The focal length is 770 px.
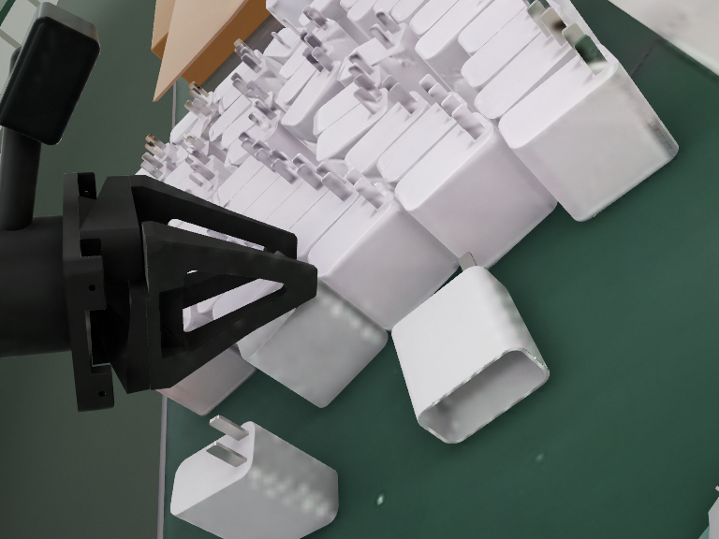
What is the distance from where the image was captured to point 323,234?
370 millimetres

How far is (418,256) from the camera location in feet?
1.174

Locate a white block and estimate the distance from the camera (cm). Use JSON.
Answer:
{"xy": [574, 139], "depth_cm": 30.1}

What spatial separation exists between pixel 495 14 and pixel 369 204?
112 millimetres

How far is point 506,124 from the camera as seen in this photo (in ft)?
1.035

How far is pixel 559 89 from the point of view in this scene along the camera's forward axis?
30.4 cm

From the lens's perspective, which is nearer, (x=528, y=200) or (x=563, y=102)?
(x=563, y=102)

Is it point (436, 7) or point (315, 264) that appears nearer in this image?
point (315, 264)

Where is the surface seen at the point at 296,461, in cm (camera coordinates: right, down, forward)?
(-2.7, 8.1, 32.8)

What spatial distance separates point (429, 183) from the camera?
1.083 ft

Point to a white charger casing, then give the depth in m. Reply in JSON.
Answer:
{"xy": [442, 356], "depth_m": 0.301}

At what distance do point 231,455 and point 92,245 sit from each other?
0.097 meters

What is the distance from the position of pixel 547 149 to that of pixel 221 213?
0.146 metres

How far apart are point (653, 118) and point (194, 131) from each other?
381 millimetres

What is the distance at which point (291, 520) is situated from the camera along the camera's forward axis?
329 mm

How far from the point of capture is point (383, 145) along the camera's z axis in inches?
14.82

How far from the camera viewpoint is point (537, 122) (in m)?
0.302

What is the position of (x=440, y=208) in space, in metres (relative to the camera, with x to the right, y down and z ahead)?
(0.034, -0.026, 0.329)

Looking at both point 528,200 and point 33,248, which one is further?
point 528,200
